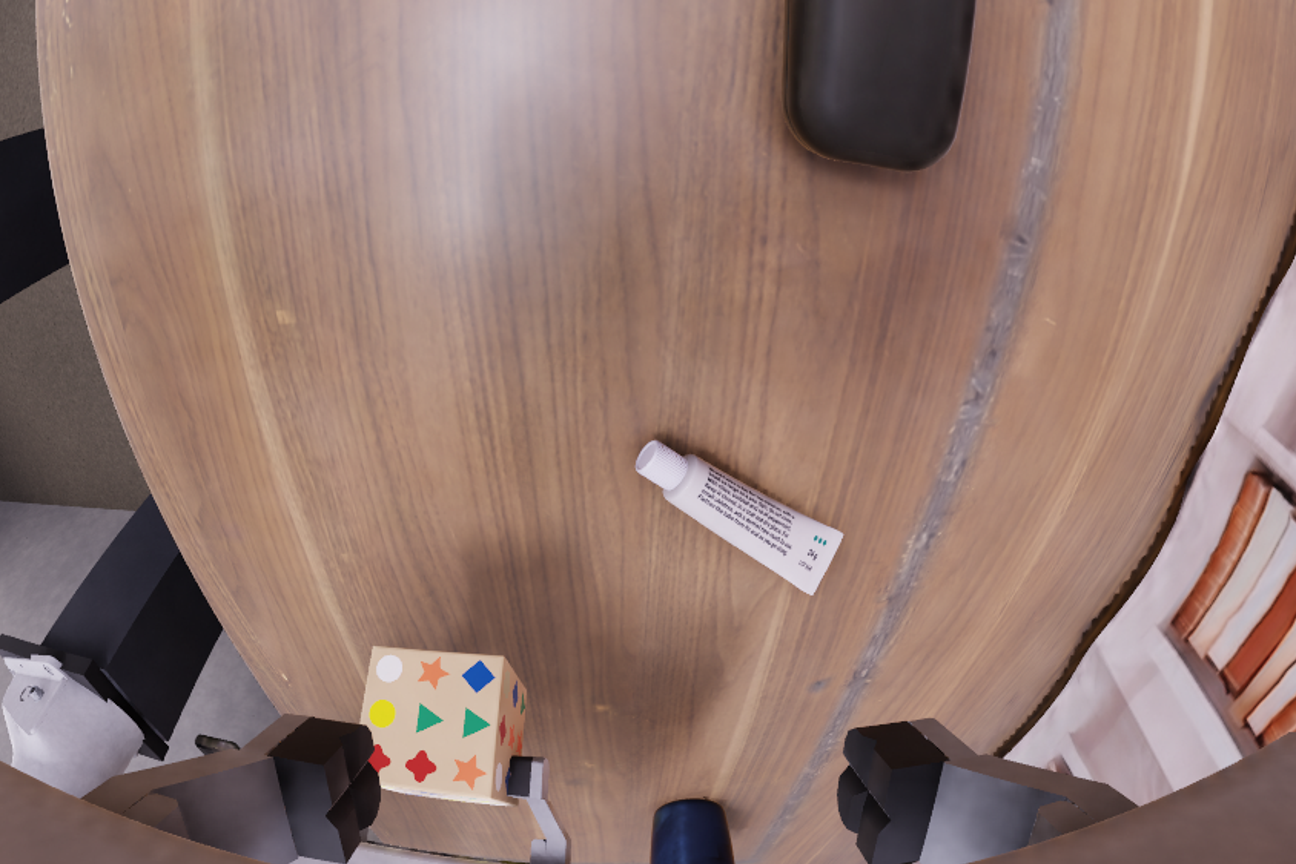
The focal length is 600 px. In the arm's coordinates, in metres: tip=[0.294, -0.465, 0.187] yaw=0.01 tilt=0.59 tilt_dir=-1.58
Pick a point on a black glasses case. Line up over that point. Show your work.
Black glasses case: pixel (899, 94)
Spot straight below the gripper: (618, 320)
Error right in the picture ≈ 0.088 m
Error up in the picture ≈ 0.102 m
Picture right, in the arm's axes = (cos(yaw), sin(yaw)) = (cos(0.01), sin(0.01)) = (1.000, 0.010)
Picture up, in the arm's axes = (-sin(yaw), cos(yaw)) = (-0.010, 1.000)
Move = error right × picture right + error up × picture up = 0.088 × (1.000, 0.010) + 0.102 × (-0.010, 1.000) = (0.087, 0.103) m
New position = tip + move = (0.294, -0.465) + (0.087, 0.103) = (0.381, -0.362) m
Length of the move = √(0.087² + 0.103²) = 0.135 m
Already lined up (within 0.02 m)? 0.135 ≥ 0.02, so no
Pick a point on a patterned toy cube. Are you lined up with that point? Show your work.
Patterned toy cube: pixel (479, 699)
Spot straight below the gripper: (618, 320)
Error right in the picture ≈ -0.051 m
Error up in the picture ≈ -0.102 m
Picture right, in the arm's axes = (cos(yaw), sin(yaw)) = (cos(0.01), sin(0.01)) = (1.000, 0.010)
Picture up, in the arm's axes = (-sin(yaw), cos(yaw)) = (-0.010, 1.000)
Move = error right × picture right + error up × picture up = -0.051 × (1.000, 0.010) + (-0.102) × (-0.010, 1.000) = (-0.050, -0.103) m
New position = tip + move = (0.294, -0.465) + (-0.050, -0.103) = (0.244, -0.568) m
Length of the move = √((-0.050)² + (-0.103)²) = 0.114 m
Lined up (within 0.02 m)? 0.114 ≥ 0.02, so no
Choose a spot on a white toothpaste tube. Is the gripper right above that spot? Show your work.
White toothpaste tube: pixel (806, 563)
Spot straight below the gripper: (618, 320)
Error right in the picture ≈ 0.099 m
Error up in the picture ≈ -0.121 m
Picture right, in the arm's axes = (cos(yaw), sin(yaw)) = (cos(0.01), sin(0.01)) = (1.000, 0.010)
Picture up, in the arm's axes = (-sin(yaw), cos(yaw)) = (-0.010, 1.000)
Move = error right × picture right + error up × picture up = 0.099 × (1.000, 0.010) + (-0.121) × (-0.010, 1.000) = (0.100, -0.120) m
New position = tip + move = (0.294, -0.465) + (0.100, -0.120) = (0.394, -0.585) m
Length of the move = √(0.100² + (-0.120)²) = 0.156 m
Lined up (within 0.02 m)? 0.156 ≥ 0.02, so no
